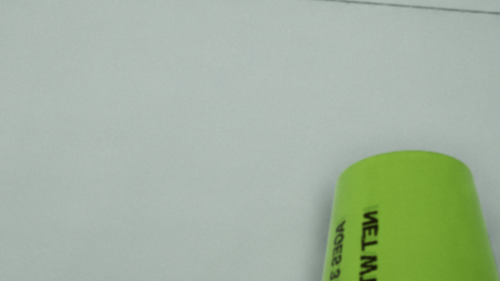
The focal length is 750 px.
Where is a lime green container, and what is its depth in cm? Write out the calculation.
Pixel: (401, 215)
Endpoints: (323, 268), (496, 263)
Size in pixels = sqrt((496 - 323)^2 + (268 - 263)^2) = 173 px
Actual size: about 3.9 cm
Distance = focal length * actual size / size in pixels = 750 * 3.9 / 173 = 16.9 cm
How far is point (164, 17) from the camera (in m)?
0.215
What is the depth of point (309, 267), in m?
0.199
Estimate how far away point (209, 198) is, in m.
0.203
